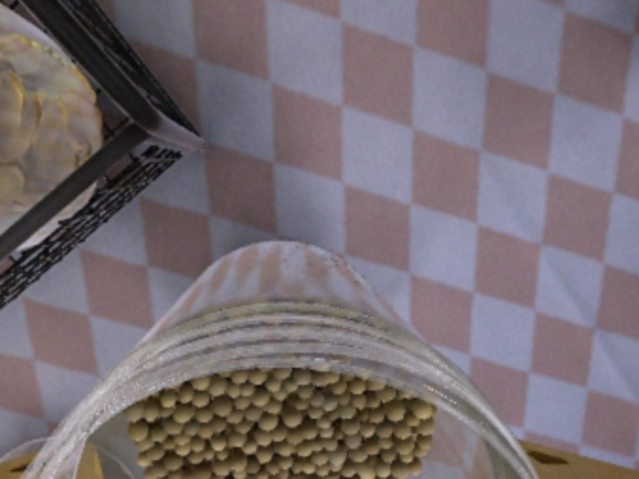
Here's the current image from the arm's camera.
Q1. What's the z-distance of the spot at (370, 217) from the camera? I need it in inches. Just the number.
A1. 7.7

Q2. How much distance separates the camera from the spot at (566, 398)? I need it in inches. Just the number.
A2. 8.7

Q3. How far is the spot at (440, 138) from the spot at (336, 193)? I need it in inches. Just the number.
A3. 2.0

